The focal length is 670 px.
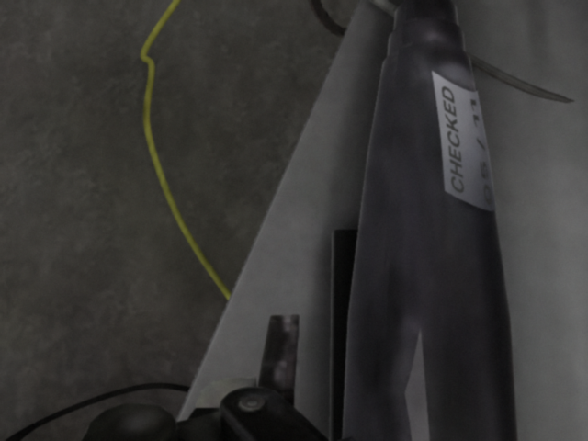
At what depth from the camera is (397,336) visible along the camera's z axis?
17.3 centimetres

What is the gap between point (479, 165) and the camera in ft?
0.63

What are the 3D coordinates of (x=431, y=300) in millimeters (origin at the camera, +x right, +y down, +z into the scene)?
(36, 21, 174)

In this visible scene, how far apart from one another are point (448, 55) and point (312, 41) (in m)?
0.87

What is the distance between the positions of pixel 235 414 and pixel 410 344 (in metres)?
0.07

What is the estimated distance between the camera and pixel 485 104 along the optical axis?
0.23m

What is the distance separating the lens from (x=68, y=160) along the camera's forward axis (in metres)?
1.01

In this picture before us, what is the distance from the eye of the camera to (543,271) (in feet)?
0.72

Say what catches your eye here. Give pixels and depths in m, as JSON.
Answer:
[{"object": "dark grey tapered cylinder", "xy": [446, 378], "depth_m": 0.170}]

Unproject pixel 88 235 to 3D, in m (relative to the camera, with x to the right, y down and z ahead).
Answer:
(-0.303, 0.022, 0.983)

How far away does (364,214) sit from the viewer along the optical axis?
0.646 ft

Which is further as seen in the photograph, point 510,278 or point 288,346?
point 510,278

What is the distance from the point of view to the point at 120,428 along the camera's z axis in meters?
0.11

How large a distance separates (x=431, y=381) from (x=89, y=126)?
3.067ft

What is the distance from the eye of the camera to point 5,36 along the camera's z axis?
3.441 feet

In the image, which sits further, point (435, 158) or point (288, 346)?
point (435, 158)
